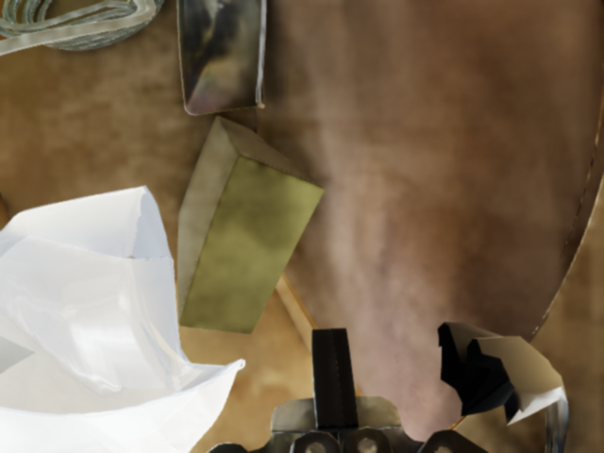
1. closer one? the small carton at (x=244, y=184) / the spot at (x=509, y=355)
the spot at (x=509, y=355)
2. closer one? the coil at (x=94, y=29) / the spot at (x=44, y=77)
the coil at (x=94, y=29)
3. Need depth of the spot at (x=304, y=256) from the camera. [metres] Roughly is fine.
That's 0.16m.
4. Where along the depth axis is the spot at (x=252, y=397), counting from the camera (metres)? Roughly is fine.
Estimated at 0.15m.
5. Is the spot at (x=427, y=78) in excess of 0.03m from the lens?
Yes
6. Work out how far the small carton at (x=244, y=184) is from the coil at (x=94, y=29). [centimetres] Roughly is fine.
It comes to 7cm.
